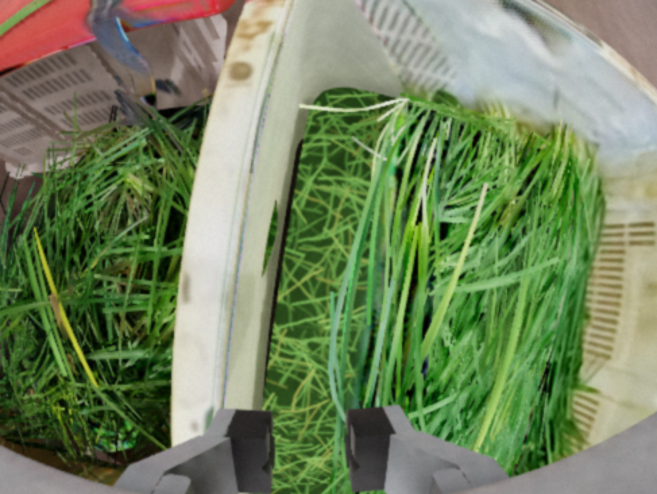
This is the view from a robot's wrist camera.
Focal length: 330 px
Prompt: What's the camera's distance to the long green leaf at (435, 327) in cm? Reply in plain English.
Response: It's about 32.3 centimeters away.

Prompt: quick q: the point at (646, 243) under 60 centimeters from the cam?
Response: yes

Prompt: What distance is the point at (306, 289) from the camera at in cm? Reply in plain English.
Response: Close to 32.6 centimeters.

